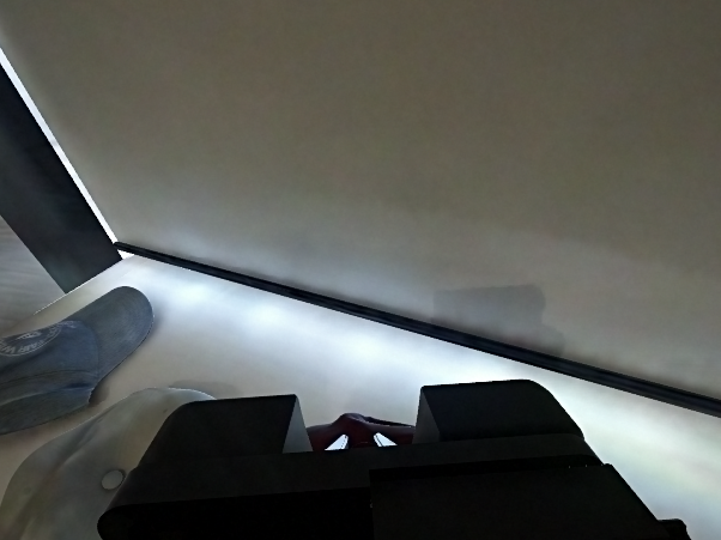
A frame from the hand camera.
Which is further into the scene, pixel (406, 503) or the blue grey cap @ (38, 372)?
A: pixel (406, 503)
B: the blue grey cap @ (38, 372)

B

Based on this photo, what's the distance between pixel (367, 82) and the blue grey cap @ (38, 372)?
A: 257mm
B: 468mm
C: 141mm
D: 78mm

B

For this image, determine the depth of pixel (545, 93).
A: 217mm
B: 480mm
C: 146mm
D: 323mm

A

Need depth of pixel (716, 504) from the camera.
A: 545mm
B: 265mm

B

What's the distance to pixel (303, 159) from the camera position?
A: 186mm
B: 324mm
C: 565mm
D: 983mm

B

Need depth of pixel (583, 355) from the camera.
A: 765mm
B: 319mm
C: 494mm
D: 206mm

B

